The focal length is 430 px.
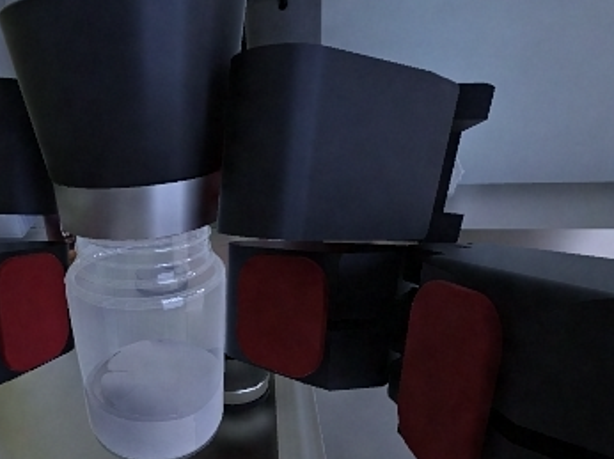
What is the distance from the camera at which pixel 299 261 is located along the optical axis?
121 mm

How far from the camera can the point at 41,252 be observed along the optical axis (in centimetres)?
11.5

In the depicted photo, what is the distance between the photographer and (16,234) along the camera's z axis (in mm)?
559

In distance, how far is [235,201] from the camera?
0.100 metres

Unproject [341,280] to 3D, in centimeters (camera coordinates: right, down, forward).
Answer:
(0.6, 1.4, 11.9)

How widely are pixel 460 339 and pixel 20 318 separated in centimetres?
10.6

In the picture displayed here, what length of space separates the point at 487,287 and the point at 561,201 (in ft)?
2.803

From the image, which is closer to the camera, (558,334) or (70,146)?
(558,334)

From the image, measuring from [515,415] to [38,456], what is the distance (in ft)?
0.834

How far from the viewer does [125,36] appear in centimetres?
8.9

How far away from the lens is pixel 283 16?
17.97 inches

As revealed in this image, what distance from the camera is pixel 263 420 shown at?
27.0 cm

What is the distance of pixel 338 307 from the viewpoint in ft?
0.391

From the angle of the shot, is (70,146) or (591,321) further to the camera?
(70,146)

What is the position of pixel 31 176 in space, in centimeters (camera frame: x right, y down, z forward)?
(-8.3, -1.8, 11.7)
